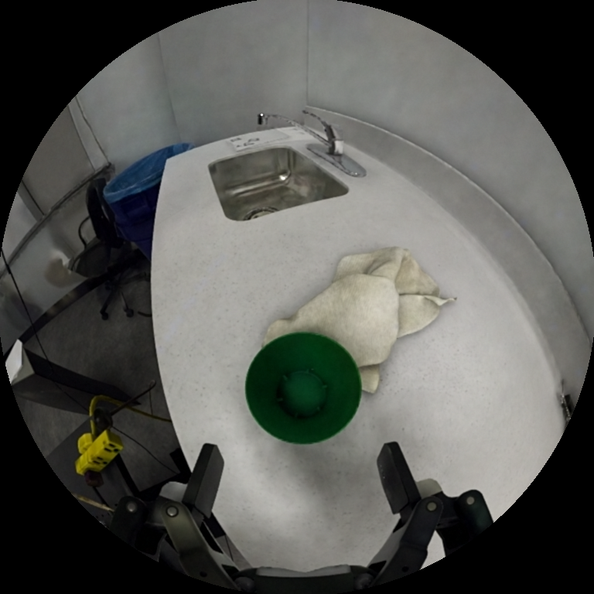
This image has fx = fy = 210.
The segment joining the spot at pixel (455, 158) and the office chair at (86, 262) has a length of 1832 mm.
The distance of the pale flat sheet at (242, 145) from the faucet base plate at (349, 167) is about 403 mm.
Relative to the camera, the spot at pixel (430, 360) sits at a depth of 205 mm.
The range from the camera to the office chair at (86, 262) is 839 mm.
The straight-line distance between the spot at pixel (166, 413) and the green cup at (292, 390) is 1142 mm.
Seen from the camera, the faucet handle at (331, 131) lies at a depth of 388 mm.
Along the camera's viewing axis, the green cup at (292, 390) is 191 mm out.
